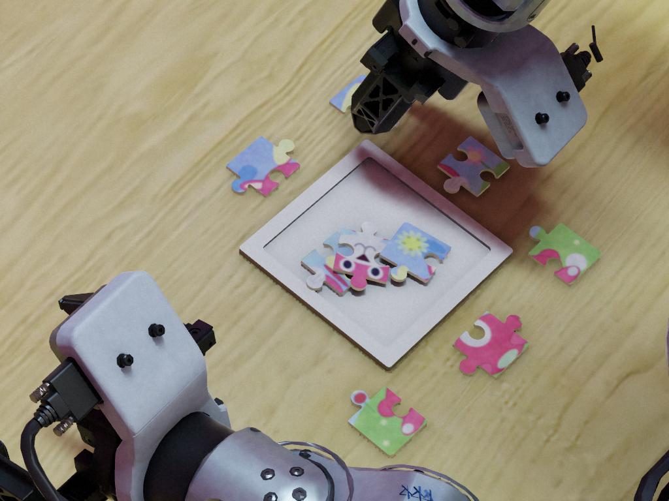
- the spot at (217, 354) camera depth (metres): 1.097
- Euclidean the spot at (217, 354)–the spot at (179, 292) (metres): 0.044
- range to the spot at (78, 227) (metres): 1.134
